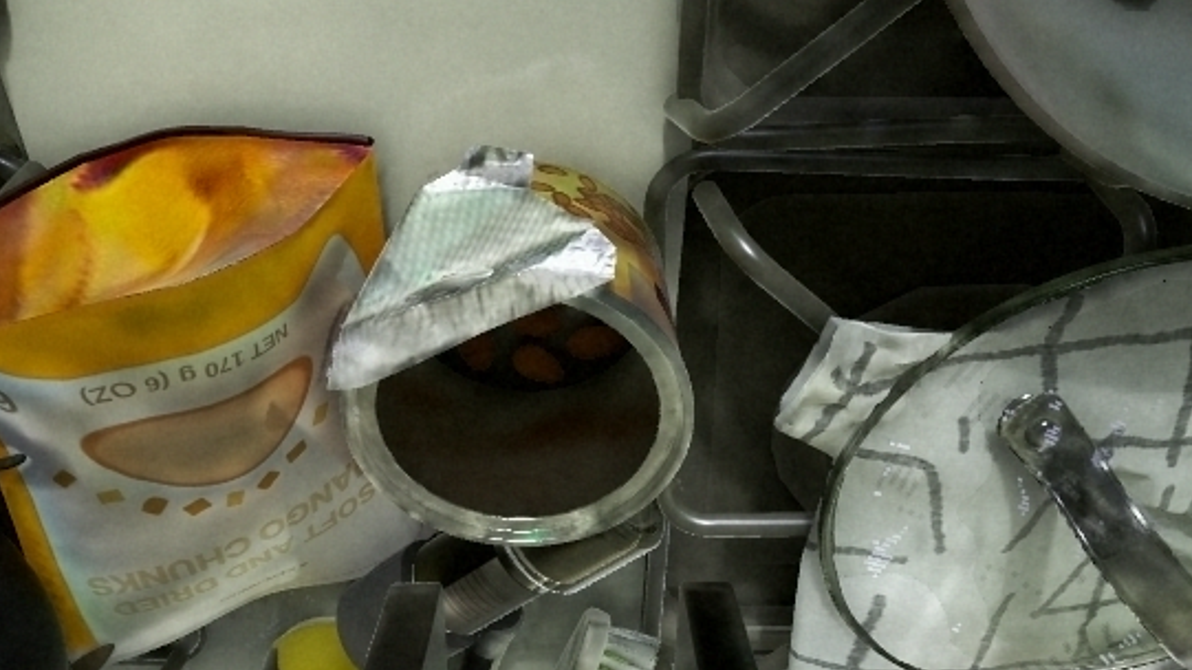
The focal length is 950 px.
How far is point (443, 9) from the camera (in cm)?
23.8
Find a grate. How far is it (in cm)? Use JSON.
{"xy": [811, 164], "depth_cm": 25.7}
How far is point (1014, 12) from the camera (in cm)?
17.9
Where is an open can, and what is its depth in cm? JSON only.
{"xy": [529, 463], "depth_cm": 27.7}
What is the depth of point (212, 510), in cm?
26.1
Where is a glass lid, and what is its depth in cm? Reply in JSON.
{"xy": [1091, 490], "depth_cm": 23.6}
